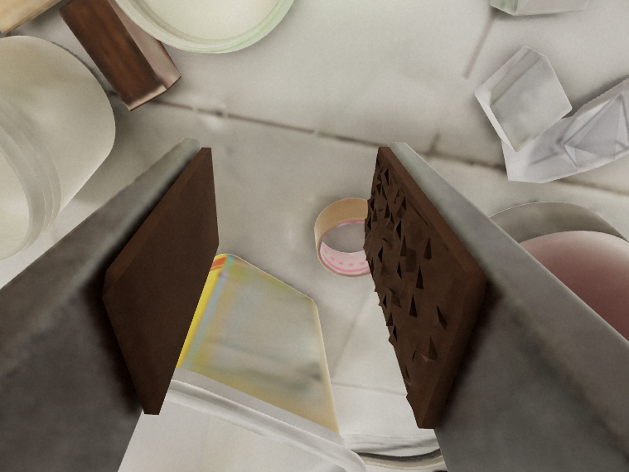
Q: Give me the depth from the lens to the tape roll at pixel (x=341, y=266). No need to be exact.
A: Approximately 0.17 m.
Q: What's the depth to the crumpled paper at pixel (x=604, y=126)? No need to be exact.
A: Approximately 0.14 m.
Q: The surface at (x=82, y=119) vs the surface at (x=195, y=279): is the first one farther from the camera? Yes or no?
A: Yes.
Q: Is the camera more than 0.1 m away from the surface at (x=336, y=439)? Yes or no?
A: Yes.
